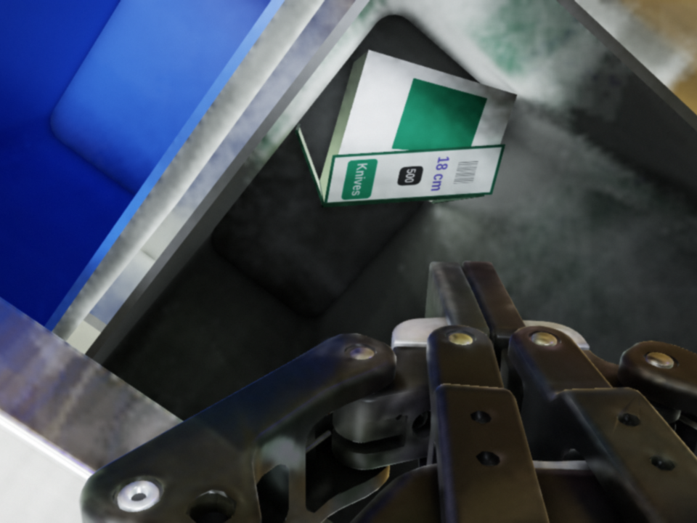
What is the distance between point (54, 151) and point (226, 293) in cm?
26.8

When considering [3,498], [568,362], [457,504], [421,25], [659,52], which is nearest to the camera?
[457,504]

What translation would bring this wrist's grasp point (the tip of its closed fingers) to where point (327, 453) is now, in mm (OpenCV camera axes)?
(-31, 27, -44)

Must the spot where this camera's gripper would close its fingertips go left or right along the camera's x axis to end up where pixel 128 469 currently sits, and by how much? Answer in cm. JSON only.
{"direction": "left", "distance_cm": 5.6}

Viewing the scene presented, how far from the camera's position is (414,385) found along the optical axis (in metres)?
0.120

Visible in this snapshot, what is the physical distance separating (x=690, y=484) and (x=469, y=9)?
14.30 inches

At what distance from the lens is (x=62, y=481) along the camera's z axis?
151 millimetres

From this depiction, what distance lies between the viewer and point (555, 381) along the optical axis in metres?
0.112

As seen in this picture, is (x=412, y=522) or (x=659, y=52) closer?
(x=412, y=522)

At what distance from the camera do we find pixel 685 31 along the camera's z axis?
236 millimetres

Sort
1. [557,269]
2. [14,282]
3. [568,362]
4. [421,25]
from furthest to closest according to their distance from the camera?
[421,25] > [14,282] > [557,269] > [568,362]

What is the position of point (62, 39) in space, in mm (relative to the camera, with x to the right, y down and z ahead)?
(-301, -234, 701)

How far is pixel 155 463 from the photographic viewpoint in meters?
0.090

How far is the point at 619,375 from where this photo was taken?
12.3cm

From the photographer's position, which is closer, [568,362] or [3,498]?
[568,362]

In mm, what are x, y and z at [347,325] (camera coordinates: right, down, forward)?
(-2, 74, 787)

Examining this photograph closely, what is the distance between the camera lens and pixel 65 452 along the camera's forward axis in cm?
15.1

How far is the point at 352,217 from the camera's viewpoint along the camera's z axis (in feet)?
2.809

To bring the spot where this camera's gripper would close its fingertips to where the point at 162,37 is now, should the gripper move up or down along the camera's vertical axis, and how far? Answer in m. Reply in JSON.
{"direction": "up", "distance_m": 0.272}

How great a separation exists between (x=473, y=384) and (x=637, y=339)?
11.32 inches

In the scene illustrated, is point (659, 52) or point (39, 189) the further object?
point (39, 189)

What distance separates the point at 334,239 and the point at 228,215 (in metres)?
0.139

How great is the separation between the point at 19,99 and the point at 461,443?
0.741 metres

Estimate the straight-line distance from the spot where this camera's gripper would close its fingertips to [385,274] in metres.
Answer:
0.616

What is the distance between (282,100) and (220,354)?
49.5 cm

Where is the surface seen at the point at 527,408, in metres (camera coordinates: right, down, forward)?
(0.031, 0.025, 0.117)

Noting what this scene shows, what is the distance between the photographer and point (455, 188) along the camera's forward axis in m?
0.621
